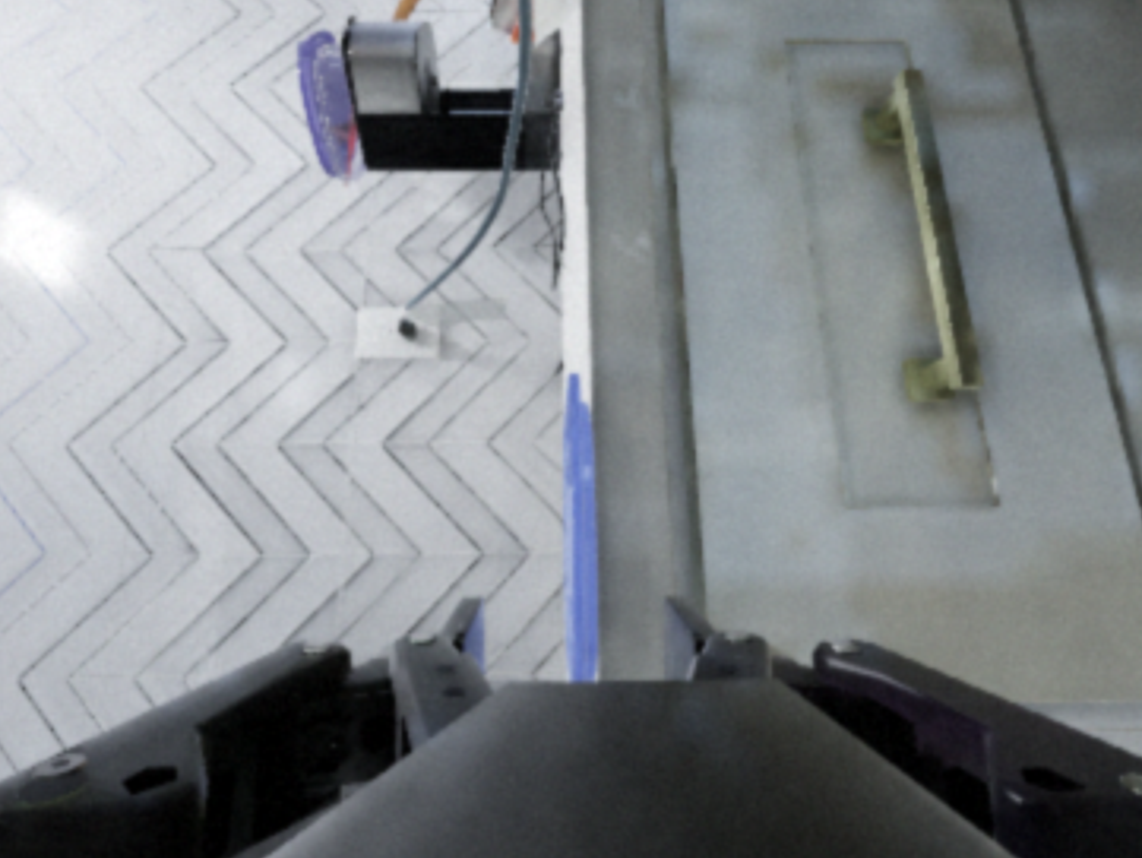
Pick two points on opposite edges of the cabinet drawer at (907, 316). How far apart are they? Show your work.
Real size ≈ 19.0 cm
Edge pixels: (677, 332), (1088, 305)
Size in the image = √((1088 - 677)² + (332 - 305)²) = 412 px
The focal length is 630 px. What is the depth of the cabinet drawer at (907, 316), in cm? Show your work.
Distance = focal length × real size / size in the image = 630 × 19.0 / 412 = 29.1 cm
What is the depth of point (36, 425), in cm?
89.5
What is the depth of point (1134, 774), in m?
0.072
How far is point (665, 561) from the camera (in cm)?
24.1
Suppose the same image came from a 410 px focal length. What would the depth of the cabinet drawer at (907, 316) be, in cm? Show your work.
Distance = focal length × real size / size in the image = 410 × 19.0 / 412 = 18.9 cm
